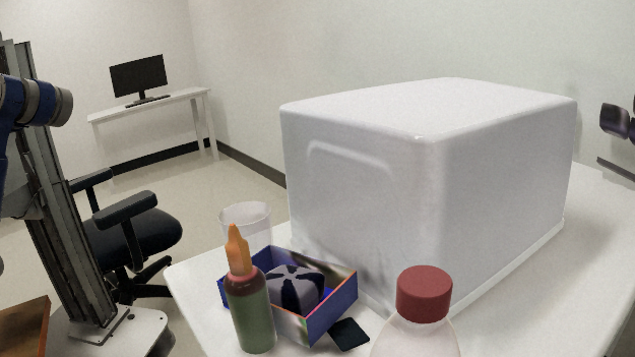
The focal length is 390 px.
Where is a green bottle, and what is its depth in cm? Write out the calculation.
Location: (261, 339)
Endpoints: (225, 294), (266, 283)
Apparent size = sqrt((266 - 225)^2 + (294 - 283)^2) = 42 px
Real size: about 4.9 cm
Distance from the camera = focal length * real size / apparent size = 390 * 4.9 / 42 = 45.5 cm
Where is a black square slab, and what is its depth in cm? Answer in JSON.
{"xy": [352, 337], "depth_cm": 48.7}
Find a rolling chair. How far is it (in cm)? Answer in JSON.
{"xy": [119, 231], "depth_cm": 152.8}
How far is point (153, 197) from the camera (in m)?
1.325
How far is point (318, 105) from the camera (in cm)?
55.1
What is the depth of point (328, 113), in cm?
49.2
